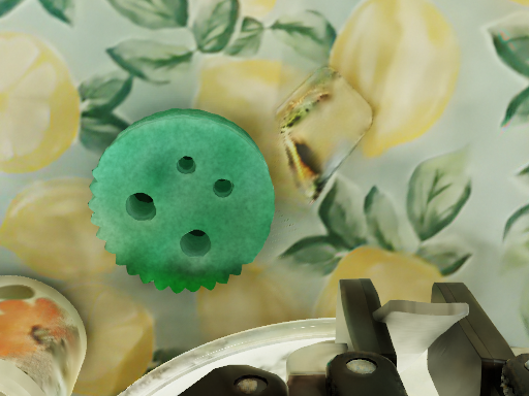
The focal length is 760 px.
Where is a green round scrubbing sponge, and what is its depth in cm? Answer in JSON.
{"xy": [243, 209], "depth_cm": 38.2}
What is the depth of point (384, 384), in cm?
11.6
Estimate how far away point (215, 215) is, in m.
0.383
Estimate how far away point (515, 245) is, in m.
0.429
